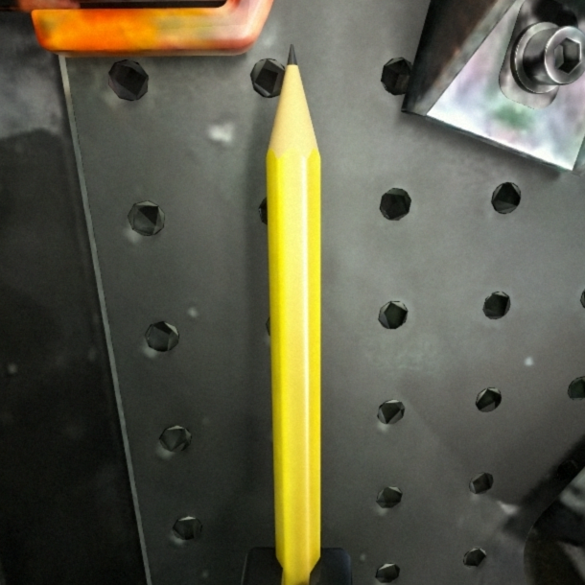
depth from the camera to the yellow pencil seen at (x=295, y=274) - 8 cm
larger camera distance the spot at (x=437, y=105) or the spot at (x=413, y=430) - the spot at (x=413, y=430)
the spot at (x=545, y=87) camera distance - 9 cm
